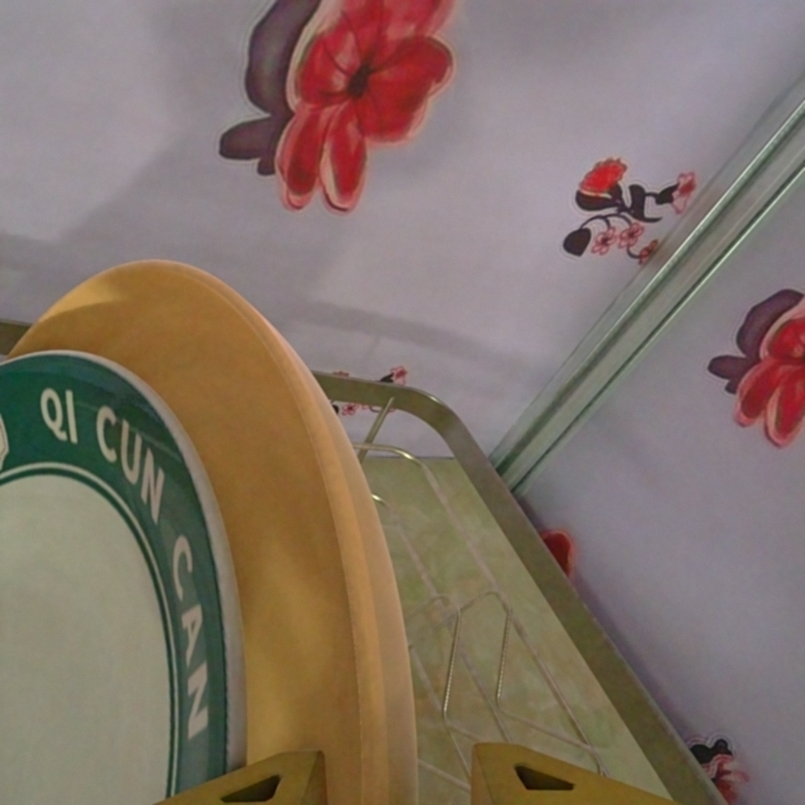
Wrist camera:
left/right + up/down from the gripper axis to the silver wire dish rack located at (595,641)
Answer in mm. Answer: Right: 75 millimetres, down: 91 millimetres.
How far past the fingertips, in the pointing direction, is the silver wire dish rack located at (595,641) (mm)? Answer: 153 millimetres.
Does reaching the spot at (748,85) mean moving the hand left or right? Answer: Right.
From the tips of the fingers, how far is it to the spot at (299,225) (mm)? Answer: 267 millimetres.
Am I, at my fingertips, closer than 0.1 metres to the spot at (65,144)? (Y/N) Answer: N.
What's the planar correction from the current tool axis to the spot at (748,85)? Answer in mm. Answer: Right: 204 millimetres, up: 132 millimetres.
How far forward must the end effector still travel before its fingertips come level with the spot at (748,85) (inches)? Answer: 14.1 inches.
